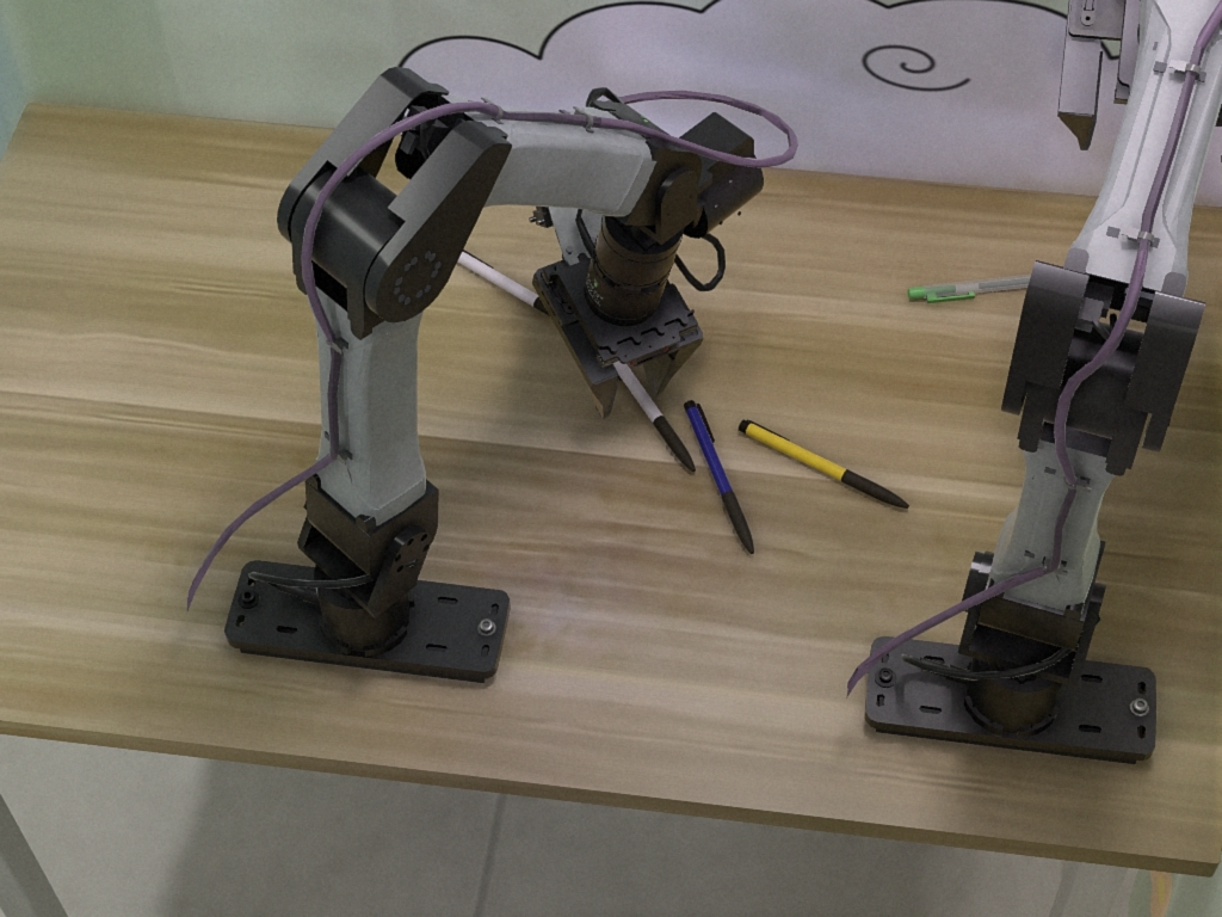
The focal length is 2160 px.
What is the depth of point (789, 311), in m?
1.744
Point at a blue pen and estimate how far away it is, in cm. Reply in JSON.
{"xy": [692, 411], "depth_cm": 167.4}
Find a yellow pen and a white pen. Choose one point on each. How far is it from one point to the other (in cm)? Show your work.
Yellow pen: pixel (851, 479), depth ≈ 163.4 cm
White pen: pixel (661, 426), depth ≈ 166.6 cm
Gap in the image plane ≈ 14.8 cm
Depth gap = 166.6 - 163.4 = 3.2 cm
Straight-line distance = sqrt(gap in the image plane^2 + depth gap^2) = sqrt(14.8^2 + 3.2^2) = 15.1 cm
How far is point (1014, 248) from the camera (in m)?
1.777
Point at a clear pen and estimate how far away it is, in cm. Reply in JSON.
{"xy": [933, 296], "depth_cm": 174.1}
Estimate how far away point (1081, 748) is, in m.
1.489
